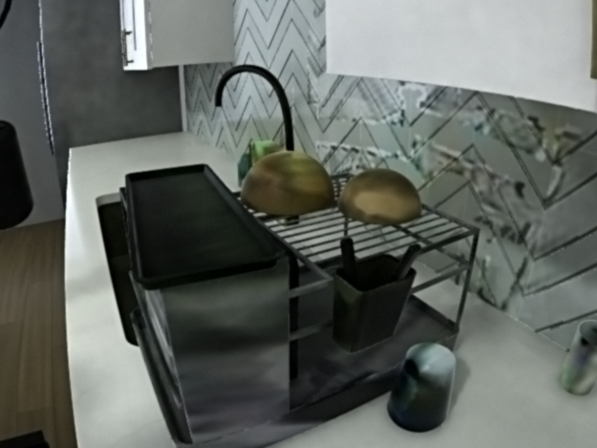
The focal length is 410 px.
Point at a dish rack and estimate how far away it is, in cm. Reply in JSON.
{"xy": [218, 388], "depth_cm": 33.5}
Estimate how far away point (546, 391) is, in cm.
41.2
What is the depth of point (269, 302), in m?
0.329
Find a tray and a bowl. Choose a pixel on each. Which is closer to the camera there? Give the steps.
Tray: at (163, 227), depth ≈ 38.0 cm
Bowl: at (388, 202), depth ≈ 45.6 cm
Compare the depths: 38.0 < 45.6
Closer to the camera: tray
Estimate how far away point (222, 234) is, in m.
0.363
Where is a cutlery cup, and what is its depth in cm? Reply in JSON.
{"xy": [379, 309], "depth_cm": 32.9}
